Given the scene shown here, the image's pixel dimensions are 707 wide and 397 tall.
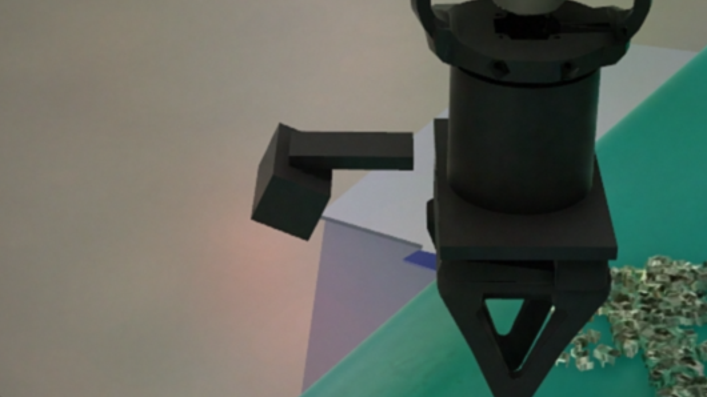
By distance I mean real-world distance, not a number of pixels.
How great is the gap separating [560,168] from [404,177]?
106.9 cm

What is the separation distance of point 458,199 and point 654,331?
19.7 centimetres

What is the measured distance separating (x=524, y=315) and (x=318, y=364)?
3.566ft

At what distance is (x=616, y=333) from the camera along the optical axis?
0.762 m

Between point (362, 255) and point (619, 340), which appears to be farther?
point (362, 255)

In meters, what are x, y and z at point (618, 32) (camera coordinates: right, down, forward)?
(0.097, -0.061, 0.575)

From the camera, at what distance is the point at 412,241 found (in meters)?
1.551

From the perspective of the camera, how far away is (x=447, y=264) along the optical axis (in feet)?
1.986

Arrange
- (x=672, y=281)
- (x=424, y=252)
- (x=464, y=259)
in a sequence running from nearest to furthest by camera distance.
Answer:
(x=464, y=259) < (x=672, y=281) < (x=424, y=252)

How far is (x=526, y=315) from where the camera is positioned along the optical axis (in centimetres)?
66.8

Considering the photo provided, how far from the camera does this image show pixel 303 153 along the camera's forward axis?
2.001 ft

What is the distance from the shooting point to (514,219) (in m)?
0.595

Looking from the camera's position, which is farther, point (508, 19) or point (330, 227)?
point (330, 227)

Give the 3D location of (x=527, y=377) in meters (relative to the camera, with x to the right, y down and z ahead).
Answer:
(0.072, 0.074, 0.652)

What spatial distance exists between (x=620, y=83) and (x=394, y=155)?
1.279m

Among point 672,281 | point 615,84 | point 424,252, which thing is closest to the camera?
point 672,281

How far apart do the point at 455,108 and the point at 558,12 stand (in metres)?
0.054

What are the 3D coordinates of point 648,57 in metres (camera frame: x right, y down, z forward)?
(0.358, -0.170, 1.905)

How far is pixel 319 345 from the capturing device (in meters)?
1.723

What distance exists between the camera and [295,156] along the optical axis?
609 millimetres

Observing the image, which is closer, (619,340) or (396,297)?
(619,340)

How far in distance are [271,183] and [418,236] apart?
3.158 feet

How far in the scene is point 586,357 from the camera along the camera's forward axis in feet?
2.455
